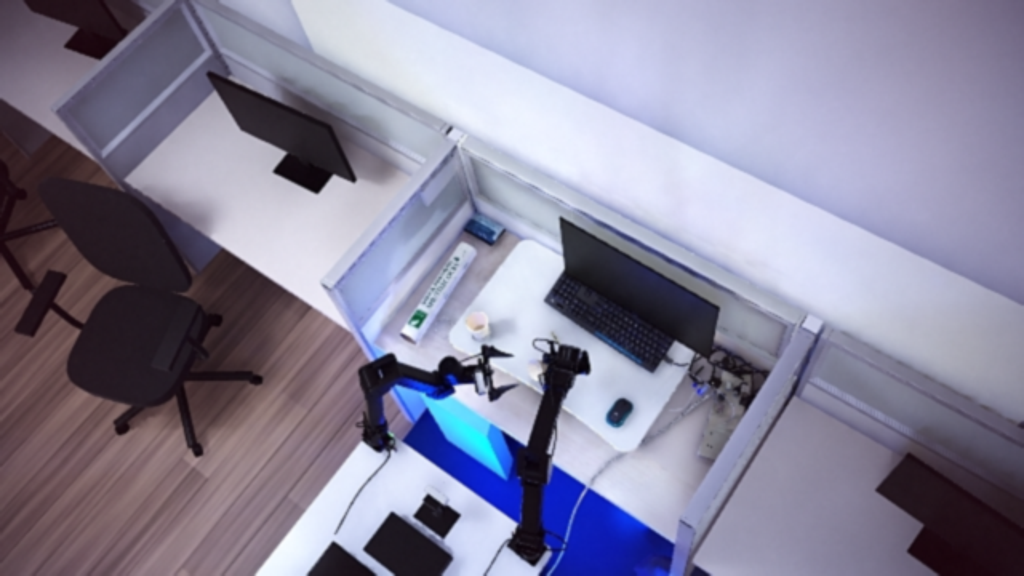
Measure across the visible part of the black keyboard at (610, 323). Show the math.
Real size ≈ 42.9 cm
Edges: (552, 286), (663, 357)
Size in pixels = √((663 − 552)² + (357 − 286)²) = 132 px
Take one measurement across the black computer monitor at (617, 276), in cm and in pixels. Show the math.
Real size ≈ 53.4 cm
Edges: (561, 242), (714, 334)
Size in pixels = √((714 − 561)² + (334 − 242)²) = 179 px
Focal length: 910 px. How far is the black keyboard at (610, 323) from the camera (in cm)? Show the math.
Distance from the camera = focal length × real size ÷ size in pixels = 910 × 42.9 ÷ 132 = 295.8 cm
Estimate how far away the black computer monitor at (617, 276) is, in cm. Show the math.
Distance from the camera = focal length × real size ÷ size in pixels = 910 × 53.4 ÷ 179 = 271.5 cm
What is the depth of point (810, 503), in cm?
263.9
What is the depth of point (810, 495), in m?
2.649
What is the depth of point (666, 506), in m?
2.682
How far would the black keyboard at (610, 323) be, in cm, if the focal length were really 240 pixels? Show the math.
Distance from the camera = focal length × real size ÷ size in pixels = 240 × 42.9 ÷ 132 = 78.0 cm
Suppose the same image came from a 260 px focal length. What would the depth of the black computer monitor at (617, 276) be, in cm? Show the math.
Distance from the camera = focal length × real size ÷ size in pixels = 260 × 53.4 ÷ 179 = 77.6 cm
